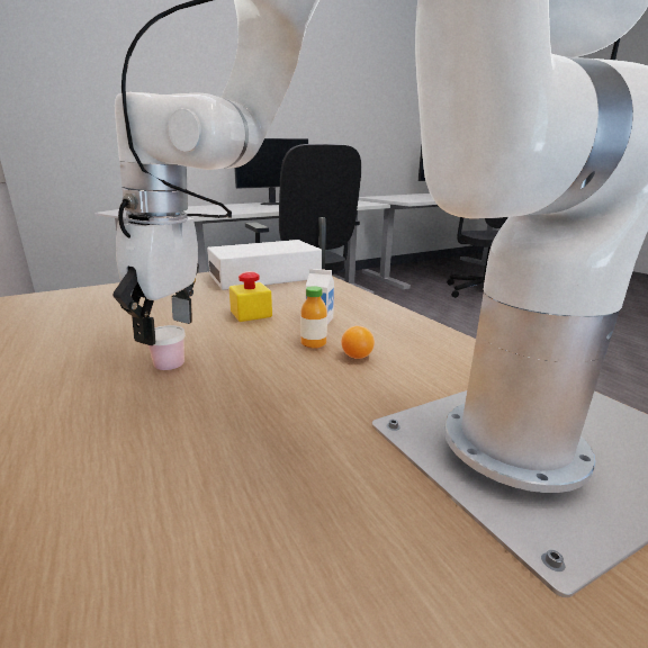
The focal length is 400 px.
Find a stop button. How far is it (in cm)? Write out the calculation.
Pixel: (248, 296)
Opposite edges: (250, 271), (250, 320)
Size in pixels = 320 - 271 = 49 px
Actual size ≈ 9.3 cm
Depth = focal length * actual size / size in pixels = 400 * 9.3 / 49 = 75.9 cm
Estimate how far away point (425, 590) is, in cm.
27.6
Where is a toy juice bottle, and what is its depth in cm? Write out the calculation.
Pixel: (315, 323)
Opposite edges: (313, 285), (313, 347)
Size in pixels = 347 - 285 = 62 px
Actual size ≈ 9.8 cm
Depth = focal length * actual size / size in pixels = 400 * 9.8 / 62 = 63.2 cm
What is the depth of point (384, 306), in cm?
82.7
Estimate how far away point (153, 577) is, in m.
0.29
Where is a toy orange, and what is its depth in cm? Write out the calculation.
Pixel: (354, 338)
Opposite edges: (340, 342), (374, 342)
Size in pixels = 374 - 340 = 34 px
Actual size ≈ 4.9 cm
Depth = focal length * actual size / size in pixels = 400 * 4.9 / 34 = 57.6 cm
